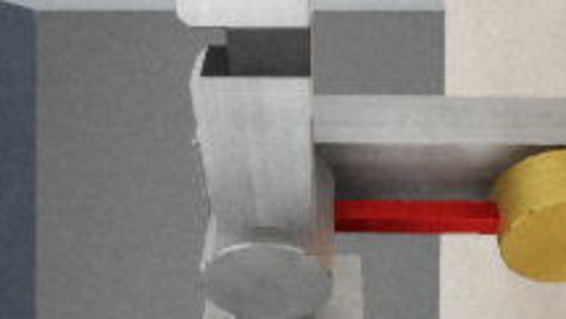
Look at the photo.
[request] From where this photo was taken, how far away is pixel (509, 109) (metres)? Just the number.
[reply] 0.102
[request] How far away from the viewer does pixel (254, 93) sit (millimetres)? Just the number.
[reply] 70
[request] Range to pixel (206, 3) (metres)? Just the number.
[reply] 0.062
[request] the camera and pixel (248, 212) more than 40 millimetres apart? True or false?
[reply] true
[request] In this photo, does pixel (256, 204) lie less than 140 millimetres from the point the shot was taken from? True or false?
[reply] true
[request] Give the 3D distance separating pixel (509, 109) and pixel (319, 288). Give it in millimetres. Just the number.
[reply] 44
